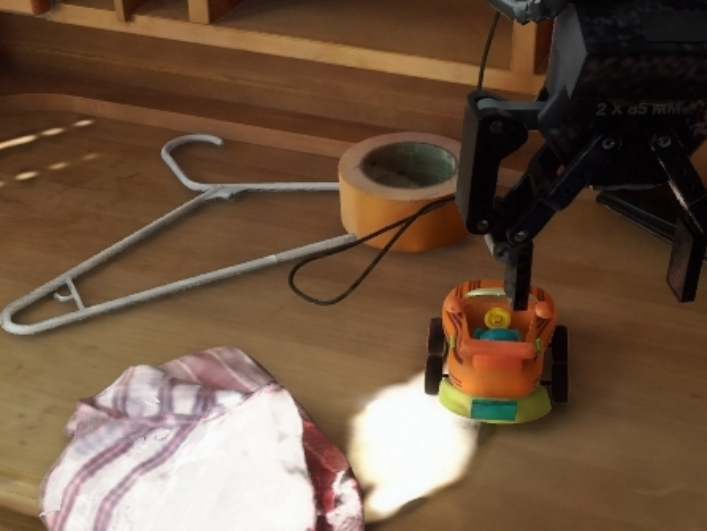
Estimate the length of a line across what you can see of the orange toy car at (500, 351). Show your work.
Physical span ≈ 9.8 cm
Endpoints: (428, 351), (568, 351)
Span in pixels = 568 − 428 = 140 px
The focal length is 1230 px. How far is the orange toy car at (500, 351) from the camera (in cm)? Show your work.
Distance = focal length × physical span / span in pixels = 1230 × 9.8 / 140 = 86.1 cm
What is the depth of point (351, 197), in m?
0.988
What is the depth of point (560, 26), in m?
0.439
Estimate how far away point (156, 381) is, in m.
0.800
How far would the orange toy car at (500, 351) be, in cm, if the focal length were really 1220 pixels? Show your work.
Distance = focal length × physical span / span in pixels = 1220 × 9.8 / 140 = 85.4 cm
